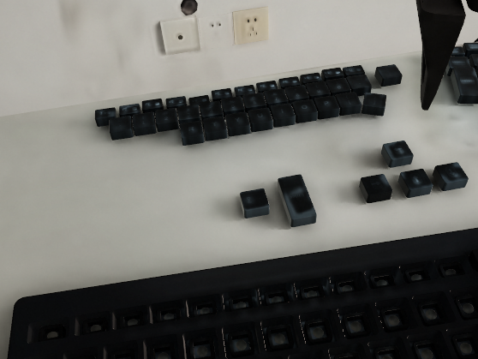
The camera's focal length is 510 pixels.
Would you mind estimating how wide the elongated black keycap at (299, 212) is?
Close to 1.7 cm.
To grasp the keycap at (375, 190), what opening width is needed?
Around 1.7 cm, I'd say.
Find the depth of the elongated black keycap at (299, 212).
It's roughly 30.5 cm from the lens.
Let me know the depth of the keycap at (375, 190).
31.2 cm or so.
